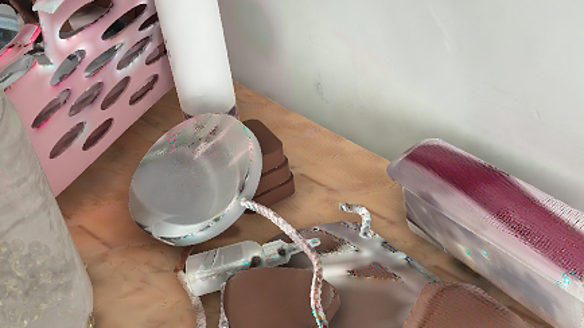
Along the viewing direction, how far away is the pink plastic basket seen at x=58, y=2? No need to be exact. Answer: Seen from the camera, the pink plastic basket seen at x=58, y=2 lies at a depth of 55 cm.
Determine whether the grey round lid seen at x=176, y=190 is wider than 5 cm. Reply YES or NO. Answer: YES.
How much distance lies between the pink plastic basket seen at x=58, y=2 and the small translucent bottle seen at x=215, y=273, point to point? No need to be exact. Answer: The distance separating the pink plastic basket seen at x=58, y=2 and the small translucent bottle seen at x=215, y=273 is roughly 21 cm.
